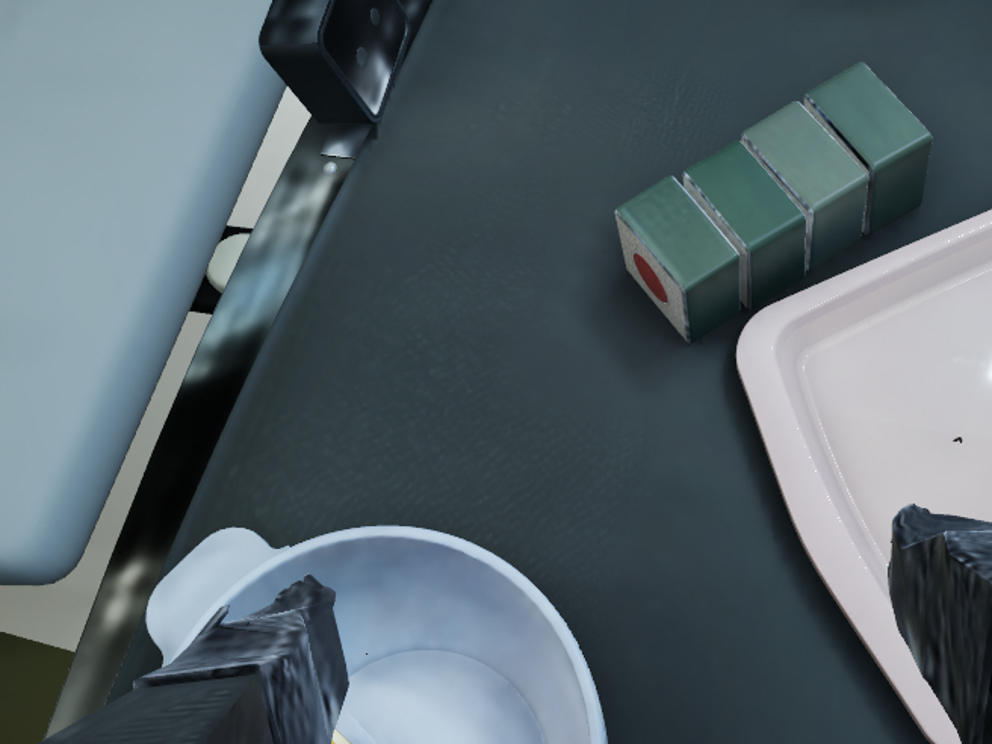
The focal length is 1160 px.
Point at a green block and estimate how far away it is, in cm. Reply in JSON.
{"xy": [687, 274], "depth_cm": 34.5}
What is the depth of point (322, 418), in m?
0.391
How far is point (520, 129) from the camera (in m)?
0.427
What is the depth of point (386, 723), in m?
0.339
